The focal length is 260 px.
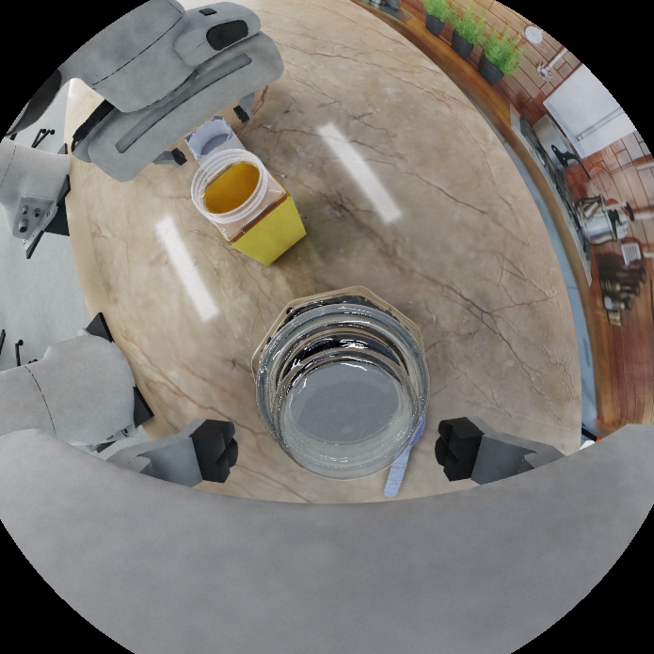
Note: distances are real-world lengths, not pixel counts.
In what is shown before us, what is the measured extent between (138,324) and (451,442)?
353mm

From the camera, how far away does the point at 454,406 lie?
0.275m

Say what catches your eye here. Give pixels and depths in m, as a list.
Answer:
- yellow jar (237, 211): 0.134 m

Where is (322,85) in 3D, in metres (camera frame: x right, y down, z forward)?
(-0.004, -0.323, 0.236)

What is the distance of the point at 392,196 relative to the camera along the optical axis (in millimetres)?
253

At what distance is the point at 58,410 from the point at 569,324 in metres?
0.656

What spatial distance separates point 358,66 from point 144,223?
0.370 metres

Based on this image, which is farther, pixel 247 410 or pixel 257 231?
pixel 247 410

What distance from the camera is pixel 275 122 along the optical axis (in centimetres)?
24.5

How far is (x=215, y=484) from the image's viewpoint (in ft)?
0.966

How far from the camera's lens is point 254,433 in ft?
0.930

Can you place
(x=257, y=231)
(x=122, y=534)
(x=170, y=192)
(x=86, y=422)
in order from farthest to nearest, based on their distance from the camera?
(x=170, y=192) → (x=86, y=422) → (x=257, y=231) → (x=122, y=534)

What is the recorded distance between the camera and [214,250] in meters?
0.263

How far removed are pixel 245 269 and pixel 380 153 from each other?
205 millimetres

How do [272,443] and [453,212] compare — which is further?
[272,443]

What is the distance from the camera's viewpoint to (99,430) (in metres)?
0.213

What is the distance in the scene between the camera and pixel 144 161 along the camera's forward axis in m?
0.172

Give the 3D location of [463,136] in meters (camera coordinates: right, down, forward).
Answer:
(0.180, -0.250, 0.240)
